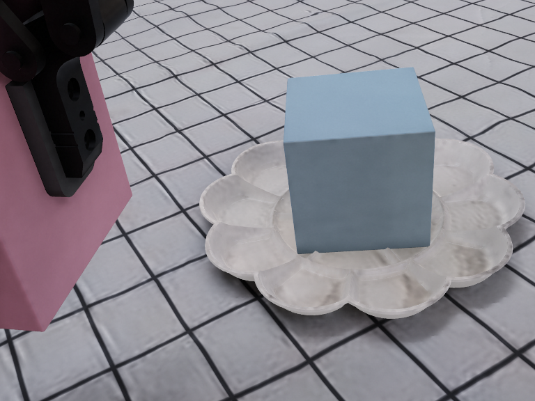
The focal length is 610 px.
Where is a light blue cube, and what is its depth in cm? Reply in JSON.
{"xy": [338, 133], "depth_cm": 28.6}
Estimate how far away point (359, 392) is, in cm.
25.6
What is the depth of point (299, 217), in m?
0.311
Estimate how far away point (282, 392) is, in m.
0.259
